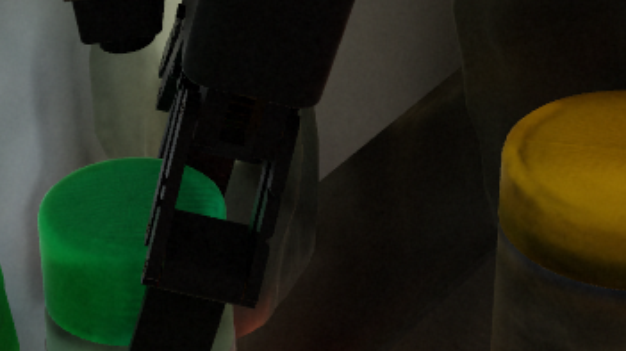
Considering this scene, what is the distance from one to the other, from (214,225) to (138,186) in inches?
2.14

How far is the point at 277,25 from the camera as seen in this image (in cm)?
80.3

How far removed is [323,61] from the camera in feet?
2.661

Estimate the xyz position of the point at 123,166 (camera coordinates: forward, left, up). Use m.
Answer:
(0.907, 0.058, 0.003)

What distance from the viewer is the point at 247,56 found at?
0.809 metres

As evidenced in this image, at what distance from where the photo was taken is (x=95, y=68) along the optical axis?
94.4cm

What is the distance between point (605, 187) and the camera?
977mm

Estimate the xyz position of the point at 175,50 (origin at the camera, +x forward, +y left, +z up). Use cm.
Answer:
(89.1, 4.1, 3.8)

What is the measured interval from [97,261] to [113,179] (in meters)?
0.039

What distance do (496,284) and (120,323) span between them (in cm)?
18.6

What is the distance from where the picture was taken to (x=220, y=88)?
81.4cm

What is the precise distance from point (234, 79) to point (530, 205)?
7.67 inches

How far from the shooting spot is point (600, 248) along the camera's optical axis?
0.968m

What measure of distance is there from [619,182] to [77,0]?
22.6 cm

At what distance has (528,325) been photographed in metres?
1.001

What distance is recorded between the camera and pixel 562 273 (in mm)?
980

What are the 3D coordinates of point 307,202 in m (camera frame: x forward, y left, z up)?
(1.056, 0.002, -0.010)
